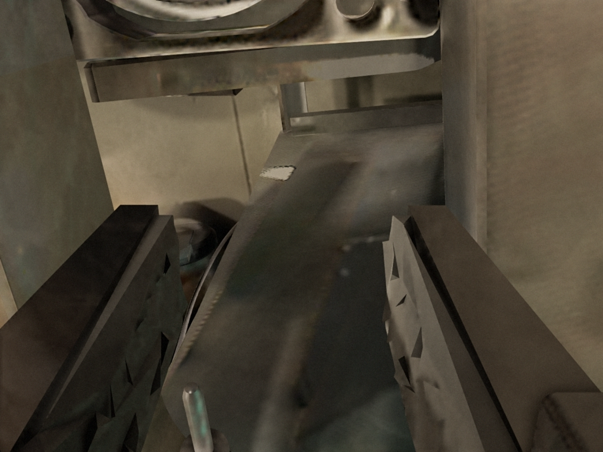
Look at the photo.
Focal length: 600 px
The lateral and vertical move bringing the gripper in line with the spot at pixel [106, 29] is 5cm to the left and 2cm up.
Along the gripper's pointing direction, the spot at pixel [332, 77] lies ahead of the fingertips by 15cm.
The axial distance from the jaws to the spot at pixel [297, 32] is 11cm.
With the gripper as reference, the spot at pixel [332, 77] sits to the right.
